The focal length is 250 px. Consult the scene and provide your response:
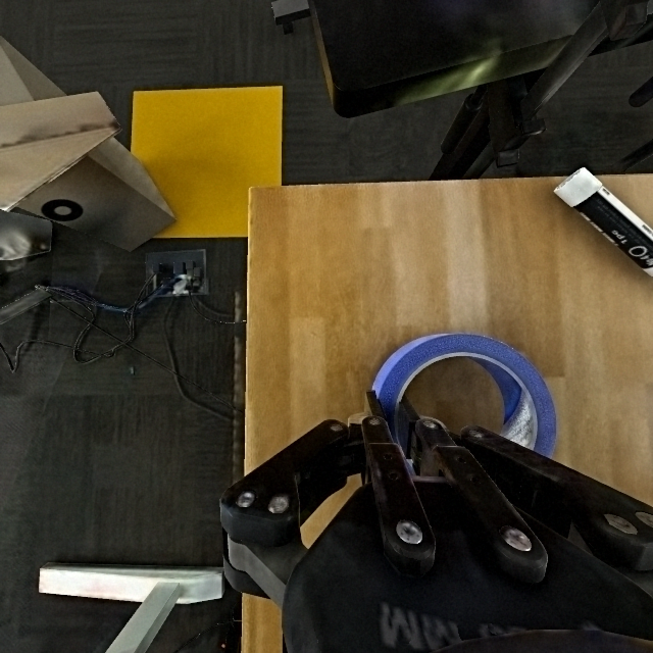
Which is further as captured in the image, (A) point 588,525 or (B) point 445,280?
(B) point 445,280

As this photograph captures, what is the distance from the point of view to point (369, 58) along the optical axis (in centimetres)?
17.9

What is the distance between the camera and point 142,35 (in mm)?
1013

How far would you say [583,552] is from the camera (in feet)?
0.206

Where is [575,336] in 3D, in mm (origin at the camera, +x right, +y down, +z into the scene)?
(179, 7, 177)

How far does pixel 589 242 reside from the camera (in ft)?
0.591

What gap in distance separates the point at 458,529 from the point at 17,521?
5.340ft

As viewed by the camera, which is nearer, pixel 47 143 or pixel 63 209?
pixel 47 143

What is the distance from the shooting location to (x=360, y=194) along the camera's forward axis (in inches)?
7.41

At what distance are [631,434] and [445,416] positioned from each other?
0.128 m

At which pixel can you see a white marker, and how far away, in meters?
(629, 231), 0.164 meters

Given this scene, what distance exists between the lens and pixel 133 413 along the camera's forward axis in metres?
0.934

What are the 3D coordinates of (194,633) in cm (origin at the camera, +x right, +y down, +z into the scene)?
(-47.5, 110.2, 88.5)

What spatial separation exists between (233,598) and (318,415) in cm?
120.0

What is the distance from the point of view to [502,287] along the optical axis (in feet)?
0.593

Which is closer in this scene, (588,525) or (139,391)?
(588,525)

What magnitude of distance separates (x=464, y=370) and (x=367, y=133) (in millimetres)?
1105

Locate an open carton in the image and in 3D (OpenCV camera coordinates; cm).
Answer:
[97, 198], at (-66.6, -37.2, 71.5)

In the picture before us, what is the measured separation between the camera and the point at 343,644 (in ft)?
0.150
